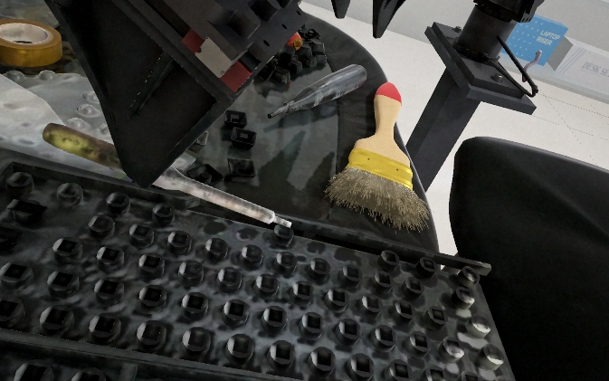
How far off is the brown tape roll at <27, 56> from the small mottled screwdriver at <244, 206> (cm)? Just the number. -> 24.2
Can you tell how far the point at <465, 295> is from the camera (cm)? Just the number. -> 25.6
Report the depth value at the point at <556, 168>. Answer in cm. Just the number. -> 54.5
